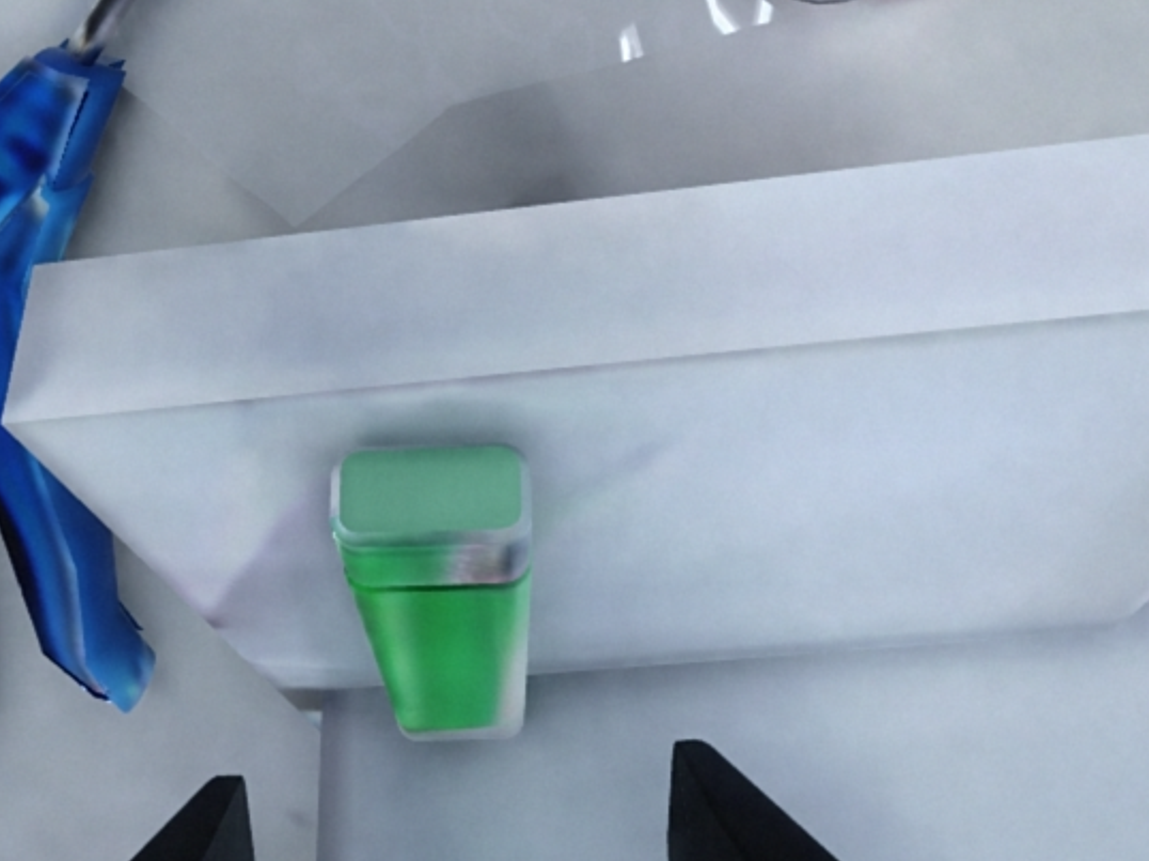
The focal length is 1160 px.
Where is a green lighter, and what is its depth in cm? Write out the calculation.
Location: (428, 567)
Endpoints: (352, 591), (529, 591)
Span in pixels = 529 - 352 = 177 px
True span ≈ 1.9 cm
Depth = focal length * true span / span in pixels = 1160 * 1.9 / 177 = 12.5 cm
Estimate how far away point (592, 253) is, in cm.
11.0
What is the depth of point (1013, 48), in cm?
21.2
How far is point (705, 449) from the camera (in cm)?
12.0
